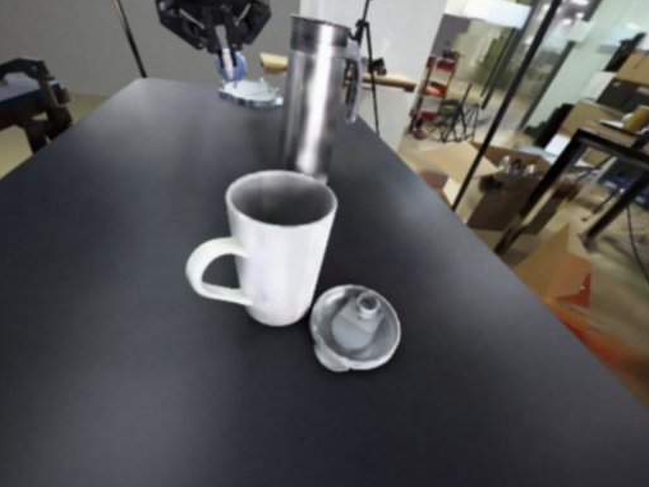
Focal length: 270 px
the plastic lid seen at 362,321 depth: 0.273 m.
the silver metal container seen at 317,108 distance from point 374,313: 0.298 m.
distance from camera to the metal mounting plate seen at 261,99: 0.802 m.
